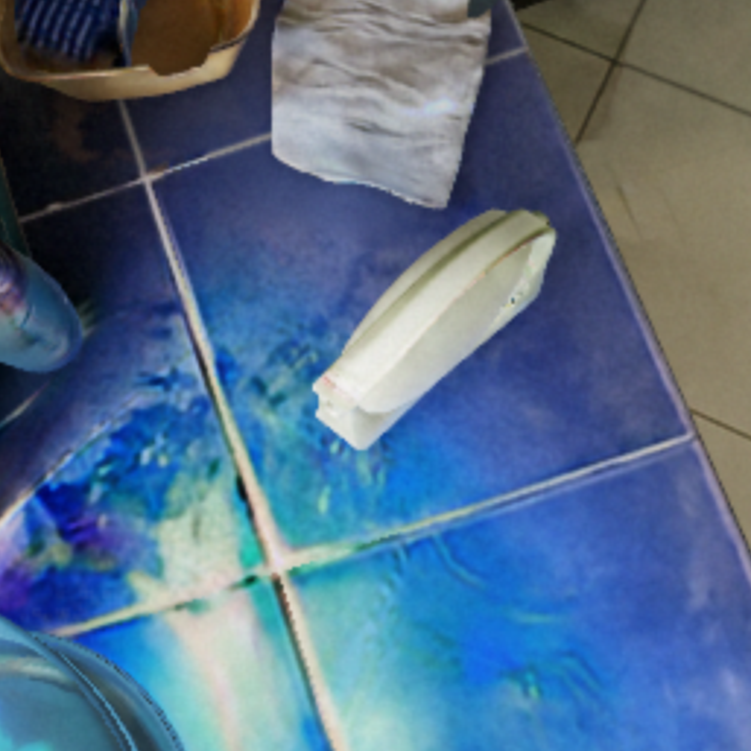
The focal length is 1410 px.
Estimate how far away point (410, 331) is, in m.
0.776
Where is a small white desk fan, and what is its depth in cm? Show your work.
Location: (422, 337)
Opposite edges: (320, 417), (546, 216)
Size in pixels = sqrt((546 - 320)**2 + (417 - 216)**2) = 302 px
Physical size ~ 17.8 cm
Depth = focal length * physical size / size in pixels = 1410 * 17.8 / 302 = 83.1 cm
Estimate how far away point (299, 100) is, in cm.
105.3
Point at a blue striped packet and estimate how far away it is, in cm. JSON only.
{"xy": [92, 4], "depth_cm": 101.8}
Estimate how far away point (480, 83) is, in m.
1.035
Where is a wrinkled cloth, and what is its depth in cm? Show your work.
Location: (378, 56)
Opposite edges: (271, 62), (479, 90)
Size in pixels = sqrt((479 - 271)**2 + (90 - 62)**2) = 210 px
Physical size ~ 15.4 cm
Depth = focal length * physical size / size in pixels = 1410 * 15.4 / 210 = 103.4 cm
